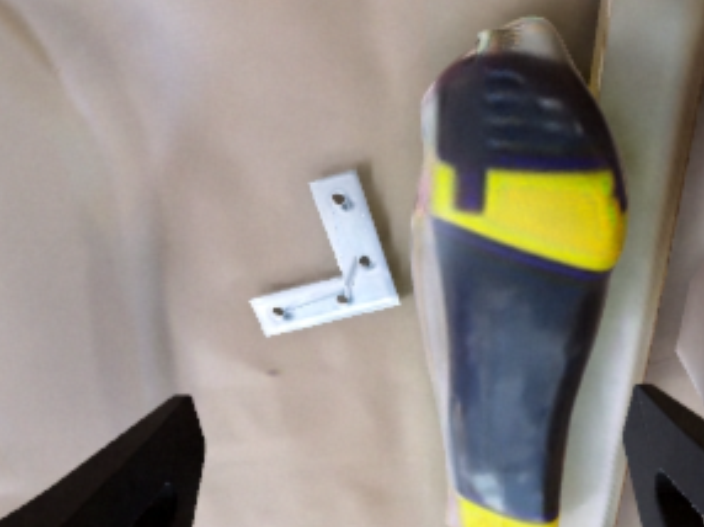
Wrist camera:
fingertips to the spot at 313,193: 7cm.
